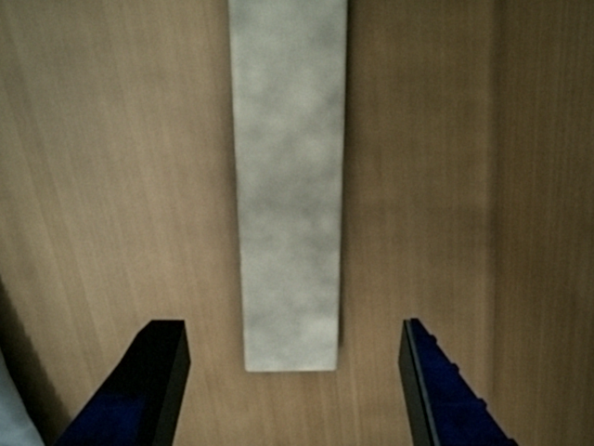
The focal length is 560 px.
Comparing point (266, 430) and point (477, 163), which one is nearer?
point (477, 163)

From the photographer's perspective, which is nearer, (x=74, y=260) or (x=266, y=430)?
(x=74, y=260)

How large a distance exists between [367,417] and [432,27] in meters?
0.133

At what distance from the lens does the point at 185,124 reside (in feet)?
0.529

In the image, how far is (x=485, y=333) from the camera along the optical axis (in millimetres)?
188

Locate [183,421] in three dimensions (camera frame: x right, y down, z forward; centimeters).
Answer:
(-4.1, 7.1, 20.0)

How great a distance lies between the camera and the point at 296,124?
15.0 cm

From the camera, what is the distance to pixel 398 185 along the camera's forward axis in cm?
16.9

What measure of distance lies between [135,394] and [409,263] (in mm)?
104

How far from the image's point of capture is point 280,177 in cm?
15.5

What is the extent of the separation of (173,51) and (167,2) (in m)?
0.013

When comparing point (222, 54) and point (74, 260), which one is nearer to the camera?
point (222, 54)

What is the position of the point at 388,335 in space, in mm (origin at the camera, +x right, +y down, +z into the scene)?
(31, 38, 188)

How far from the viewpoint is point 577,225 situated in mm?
121

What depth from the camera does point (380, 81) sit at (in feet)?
0.517

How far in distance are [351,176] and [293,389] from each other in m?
0.080

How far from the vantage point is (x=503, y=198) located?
165 millimetres
